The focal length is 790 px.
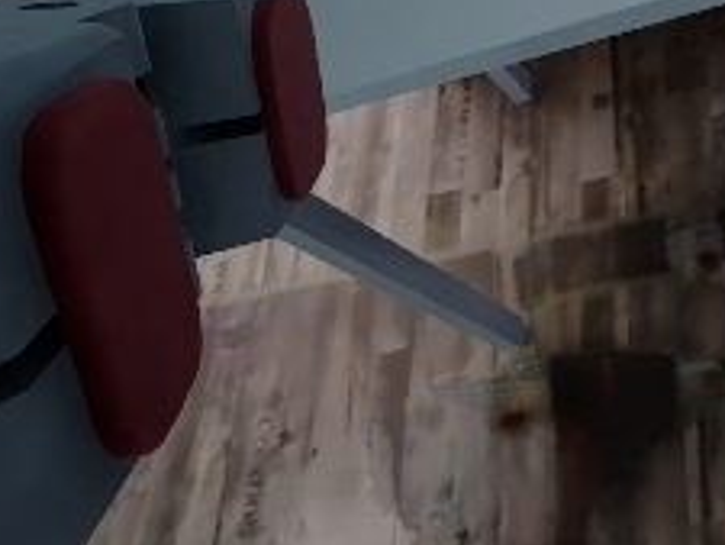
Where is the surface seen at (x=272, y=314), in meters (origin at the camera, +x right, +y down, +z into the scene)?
(-0.154, 0.078, 1.746)

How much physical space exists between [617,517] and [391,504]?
408 millimetres

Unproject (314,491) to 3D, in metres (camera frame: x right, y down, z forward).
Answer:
(-0.060, 0.377, 1.514)

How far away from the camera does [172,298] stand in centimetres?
8.4

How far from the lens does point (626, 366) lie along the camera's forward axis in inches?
47.01

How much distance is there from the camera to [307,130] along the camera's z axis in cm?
13.4

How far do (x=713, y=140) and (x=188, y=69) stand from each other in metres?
1.27

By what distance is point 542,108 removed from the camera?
1.48 m

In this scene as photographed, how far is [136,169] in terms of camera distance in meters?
0.08

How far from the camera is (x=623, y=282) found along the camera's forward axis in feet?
4.08

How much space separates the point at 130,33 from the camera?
9.7 cm

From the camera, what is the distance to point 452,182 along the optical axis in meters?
1.56

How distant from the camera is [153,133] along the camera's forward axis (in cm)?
8.2

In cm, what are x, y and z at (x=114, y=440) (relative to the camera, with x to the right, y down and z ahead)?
(-1.8, 1.3, 7.4)
